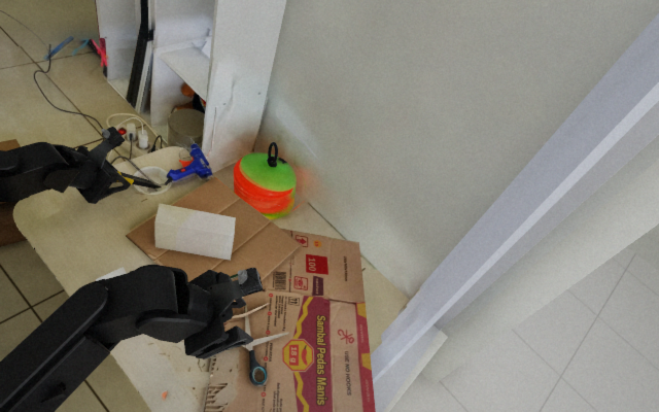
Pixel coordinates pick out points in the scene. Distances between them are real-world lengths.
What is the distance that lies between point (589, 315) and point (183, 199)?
5.336 feet

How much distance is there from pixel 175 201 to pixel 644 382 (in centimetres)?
175.7

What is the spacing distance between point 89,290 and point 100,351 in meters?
0.074

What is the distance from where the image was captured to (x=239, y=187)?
4.046 feet

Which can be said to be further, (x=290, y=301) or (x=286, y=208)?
(x=286, y=208)

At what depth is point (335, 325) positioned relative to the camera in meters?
0.889

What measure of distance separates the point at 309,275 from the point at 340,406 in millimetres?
266

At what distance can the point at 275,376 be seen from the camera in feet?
2.598

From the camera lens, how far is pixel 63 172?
0.747 meters

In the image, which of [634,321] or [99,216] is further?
[634,321]

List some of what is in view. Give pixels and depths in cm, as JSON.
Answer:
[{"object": "blue glue gun", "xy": [199, 168], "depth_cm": 101.9}, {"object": "white foam block", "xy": [180, 236], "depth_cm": 85.7}]

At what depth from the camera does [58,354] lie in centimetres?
47.3

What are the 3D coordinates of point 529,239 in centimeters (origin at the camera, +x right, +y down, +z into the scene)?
(40.0, 6.7, 88.3)

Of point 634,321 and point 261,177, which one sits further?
point 634,321

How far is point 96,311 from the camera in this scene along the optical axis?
0.493 meters

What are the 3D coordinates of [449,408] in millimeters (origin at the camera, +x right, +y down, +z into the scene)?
(366, 618, 1350)

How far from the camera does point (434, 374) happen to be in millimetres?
1356

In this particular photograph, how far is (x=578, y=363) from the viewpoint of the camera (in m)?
1.594
